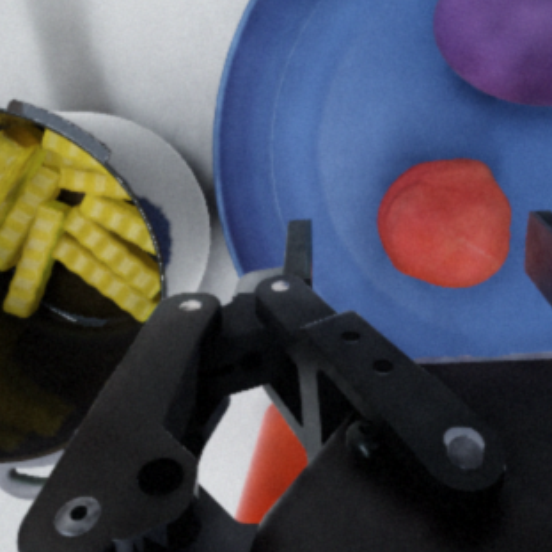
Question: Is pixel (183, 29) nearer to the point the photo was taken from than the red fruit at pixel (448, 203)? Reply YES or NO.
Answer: NO

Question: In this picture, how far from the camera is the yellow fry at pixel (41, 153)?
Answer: 22.7 centimeters

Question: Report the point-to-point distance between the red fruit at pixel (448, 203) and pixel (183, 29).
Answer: 13.8 centimeters

